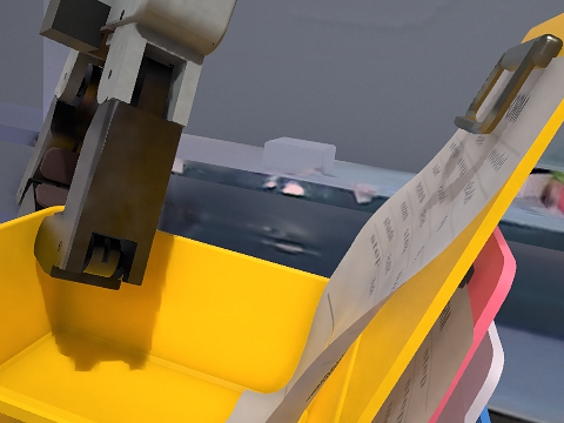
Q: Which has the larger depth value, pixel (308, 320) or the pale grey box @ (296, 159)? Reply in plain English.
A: The pale grey box @ (296, 159) is further.
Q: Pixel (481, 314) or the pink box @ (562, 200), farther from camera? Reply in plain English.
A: The pink box @ (562, 200) is further away.
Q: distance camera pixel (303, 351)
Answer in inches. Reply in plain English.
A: It's 11.0 inches away.
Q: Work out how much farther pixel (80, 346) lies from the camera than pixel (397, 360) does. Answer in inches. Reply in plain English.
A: 6.4 inches behind.
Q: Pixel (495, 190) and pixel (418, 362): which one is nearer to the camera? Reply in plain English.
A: Closer: pixel (495, 190)
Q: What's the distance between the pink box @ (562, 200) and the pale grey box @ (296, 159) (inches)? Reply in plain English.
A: approx 24.5 inches
